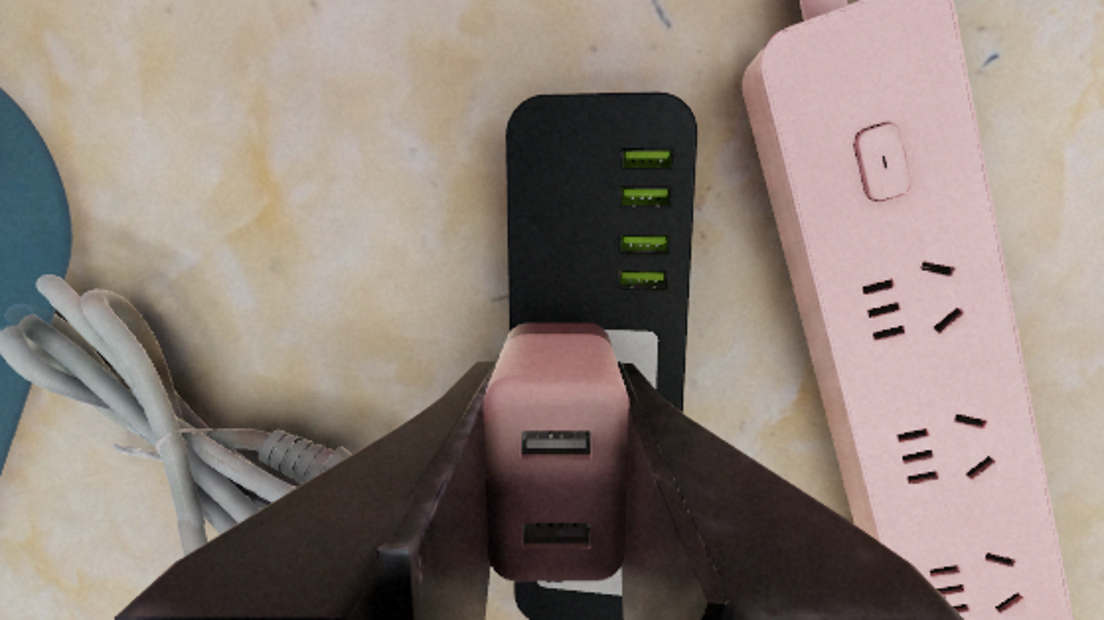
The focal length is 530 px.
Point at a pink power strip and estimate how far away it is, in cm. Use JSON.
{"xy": [889, 72], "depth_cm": 12.7}
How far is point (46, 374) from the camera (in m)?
0.17
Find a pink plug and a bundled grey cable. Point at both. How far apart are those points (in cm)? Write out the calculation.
Pink plug: at (565, 482), depth ≈ 9.6 cm
Bundled grey cable: at (218, 482), depth ≈ 17.8 cm
Gap across the image ≈ 11.9 cm
Depth gap = 17.8 - 9.6 = 8.2 cm
Straight-line distance = sqrt(gap across the image^2 + depth gap^2) = sqrt(11.9^2 + 8.2^2) = 14.5 cm
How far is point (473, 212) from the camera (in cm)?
17.7
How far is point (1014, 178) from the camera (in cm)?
15.3
